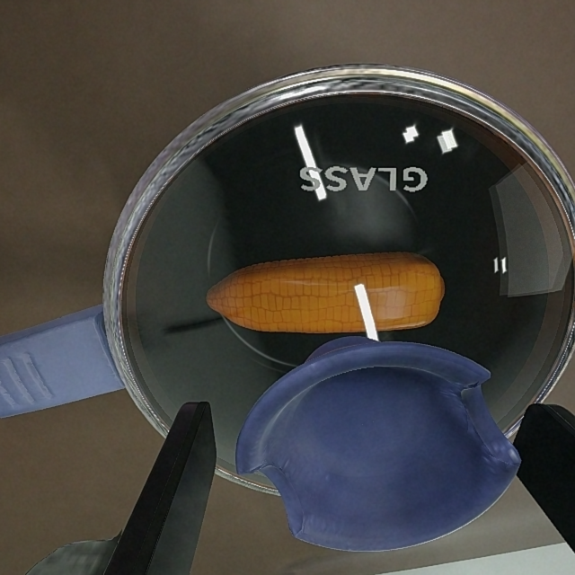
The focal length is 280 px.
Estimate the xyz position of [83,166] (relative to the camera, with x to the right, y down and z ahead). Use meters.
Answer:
(-0.119, -0.070, 0.165)

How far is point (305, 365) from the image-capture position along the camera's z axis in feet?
0.172

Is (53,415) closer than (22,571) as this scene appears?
Yes

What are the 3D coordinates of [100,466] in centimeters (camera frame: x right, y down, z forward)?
(-16.9, 16.2, 25.6)

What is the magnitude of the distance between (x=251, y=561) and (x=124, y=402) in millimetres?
236

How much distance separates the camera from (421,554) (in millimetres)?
299

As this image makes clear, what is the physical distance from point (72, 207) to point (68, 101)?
0.057m

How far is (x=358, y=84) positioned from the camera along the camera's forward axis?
0.073 metres

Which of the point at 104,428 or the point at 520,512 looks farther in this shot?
the point at 520,512

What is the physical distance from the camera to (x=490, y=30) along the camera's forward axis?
13.9 centimetres

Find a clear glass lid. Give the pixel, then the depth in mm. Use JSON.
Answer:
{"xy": [410, 290], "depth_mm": 79}

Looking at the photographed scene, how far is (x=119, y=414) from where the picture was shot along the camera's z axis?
233mm

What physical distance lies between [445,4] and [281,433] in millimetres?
200

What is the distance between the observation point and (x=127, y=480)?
0.860ft

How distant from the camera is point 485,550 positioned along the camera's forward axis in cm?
29.6

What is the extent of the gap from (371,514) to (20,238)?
0.238 meters

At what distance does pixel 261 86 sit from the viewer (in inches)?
2.94

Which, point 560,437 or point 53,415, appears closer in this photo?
point 560,437
